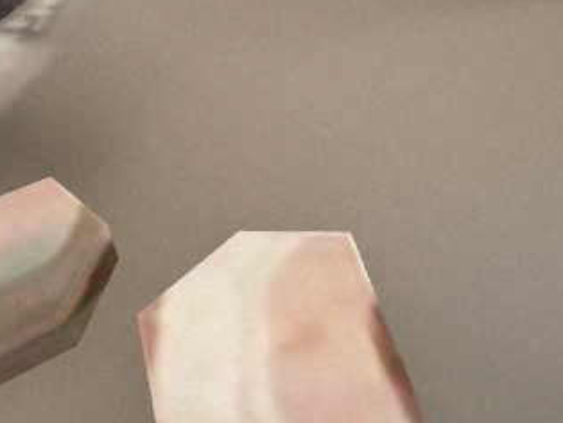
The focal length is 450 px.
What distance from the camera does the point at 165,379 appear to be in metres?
0.074

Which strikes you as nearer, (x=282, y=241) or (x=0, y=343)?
(x=0, y=343)

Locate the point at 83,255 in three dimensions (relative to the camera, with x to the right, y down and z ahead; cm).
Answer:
(-3.9, 0.9, 8.5)

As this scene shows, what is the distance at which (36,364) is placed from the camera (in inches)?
3.31

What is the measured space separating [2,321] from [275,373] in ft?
0.165

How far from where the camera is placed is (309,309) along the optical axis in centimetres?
8.6

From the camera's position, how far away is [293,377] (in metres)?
0.078

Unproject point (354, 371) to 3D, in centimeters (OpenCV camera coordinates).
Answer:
(1.3, 2.8, 8.0)

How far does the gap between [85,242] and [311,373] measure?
5.1 centimetres

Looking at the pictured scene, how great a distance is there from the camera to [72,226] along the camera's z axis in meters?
0.089

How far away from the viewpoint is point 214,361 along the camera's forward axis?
77 millimetres

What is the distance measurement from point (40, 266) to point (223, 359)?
40 mm

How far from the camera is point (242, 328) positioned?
0.267 feet

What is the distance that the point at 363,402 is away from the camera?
7.7 cm

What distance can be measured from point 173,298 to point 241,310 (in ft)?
0.043

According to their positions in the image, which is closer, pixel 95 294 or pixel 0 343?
pixel 0 343

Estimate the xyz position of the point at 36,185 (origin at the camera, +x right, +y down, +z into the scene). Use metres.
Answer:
(-0.054, -0.006, 0.093)

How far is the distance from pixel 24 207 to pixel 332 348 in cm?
6.9

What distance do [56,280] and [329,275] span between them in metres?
0.053

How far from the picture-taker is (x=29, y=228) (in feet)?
0.285
